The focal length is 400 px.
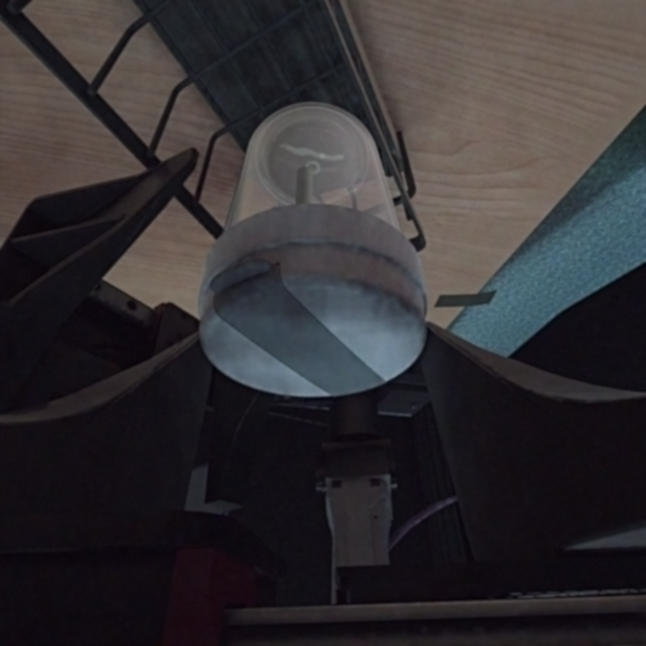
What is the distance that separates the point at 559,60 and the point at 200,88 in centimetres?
19.9

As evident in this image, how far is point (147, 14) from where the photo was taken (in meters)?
0.164

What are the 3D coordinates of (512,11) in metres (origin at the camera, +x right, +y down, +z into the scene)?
(0.098, -0.161, 0.205)

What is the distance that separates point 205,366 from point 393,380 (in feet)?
1.286

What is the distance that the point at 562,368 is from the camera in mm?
1136

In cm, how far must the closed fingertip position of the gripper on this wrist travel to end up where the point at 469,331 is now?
152.5

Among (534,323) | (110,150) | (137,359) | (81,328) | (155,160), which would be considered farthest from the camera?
(534,323)

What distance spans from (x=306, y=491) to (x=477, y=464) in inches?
59.86

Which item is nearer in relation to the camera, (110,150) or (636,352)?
(110,150)

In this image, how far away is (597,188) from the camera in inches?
40.15

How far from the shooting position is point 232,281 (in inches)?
4.54

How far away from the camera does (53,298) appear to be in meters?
0.131

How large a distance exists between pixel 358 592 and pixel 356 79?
0.474ft

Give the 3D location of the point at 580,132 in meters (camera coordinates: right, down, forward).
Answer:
(0.168, -0.125, 0.259)

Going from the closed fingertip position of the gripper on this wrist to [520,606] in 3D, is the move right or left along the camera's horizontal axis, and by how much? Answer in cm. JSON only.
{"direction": "right", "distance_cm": 1.9}

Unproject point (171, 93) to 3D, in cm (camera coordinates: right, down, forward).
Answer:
(-7.0, -10.7, 18.4)

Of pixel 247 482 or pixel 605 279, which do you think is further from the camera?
pixel 605 279

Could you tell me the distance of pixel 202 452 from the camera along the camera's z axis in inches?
58.43

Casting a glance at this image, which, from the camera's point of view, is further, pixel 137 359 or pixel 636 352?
pixel 636 352

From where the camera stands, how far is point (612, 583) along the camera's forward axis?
68 mm

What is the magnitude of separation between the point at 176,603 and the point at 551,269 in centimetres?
145.8

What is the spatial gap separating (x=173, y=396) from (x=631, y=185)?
1.283 meters

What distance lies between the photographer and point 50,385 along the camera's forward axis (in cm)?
15.0

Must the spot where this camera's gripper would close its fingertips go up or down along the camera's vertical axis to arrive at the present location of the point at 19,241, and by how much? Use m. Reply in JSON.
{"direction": "up", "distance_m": 0.031}

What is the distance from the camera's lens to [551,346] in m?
1.184

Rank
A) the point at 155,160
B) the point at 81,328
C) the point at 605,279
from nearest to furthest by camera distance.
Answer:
1. the point at 155,160
2. the point at 81,328
3. the point at 605,279

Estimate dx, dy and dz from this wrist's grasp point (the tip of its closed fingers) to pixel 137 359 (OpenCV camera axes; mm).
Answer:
(-95, 20, 65)
